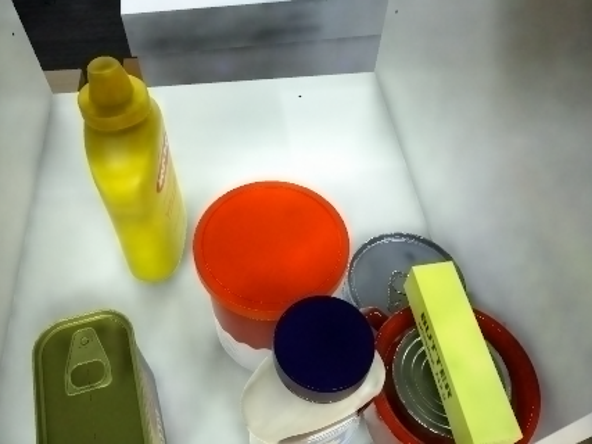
**Question:** Estimate the camera's range to the yellow mustard bottle at (140, 222). Use mm. Answer in a sentence.
**Answer:** From the viewpoint of this photo, the yellow mustard bottle at (140, 222) is 339 millimeters away.

**Question:** Determine the additional camera distance of the spot at (179, 33) over the spot at (198, 204). Use mm. Answer in a sentence.
**Answer:** The spot at (179, 33) is more remote from the camera than the spot at (198, 204) by 361 millimeters.

**Question:** How far is the spot at (183, 425) from where the picture was taken (mm)? Answer in a sentence.
**Answer:** The distance between the lens and the spot at (183, 425) is 345 millimeters.

**Question:** Of the spot at (571, 6) and the spot at (495, 24), which one is farther from the camera? Answer in a sentence.
**Answer:** Of the two, the spot at (495, 24) and the spot at (571, 6), the farther is the spot at (495, 24).

